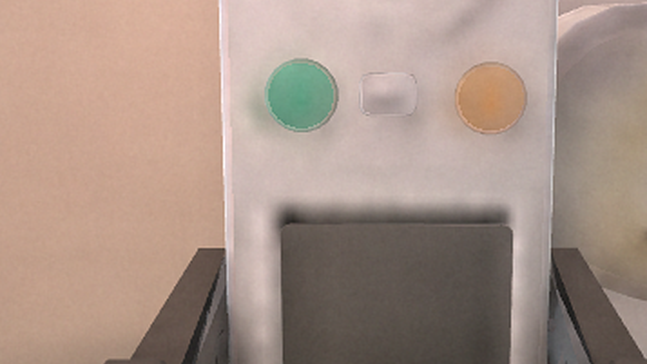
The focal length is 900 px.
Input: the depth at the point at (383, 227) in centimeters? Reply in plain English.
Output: I'd say 12.6 centimetres.
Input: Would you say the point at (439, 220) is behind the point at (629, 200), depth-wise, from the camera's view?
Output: no
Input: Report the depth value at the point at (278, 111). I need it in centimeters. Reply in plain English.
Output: I'd say 12.4 centimetres.
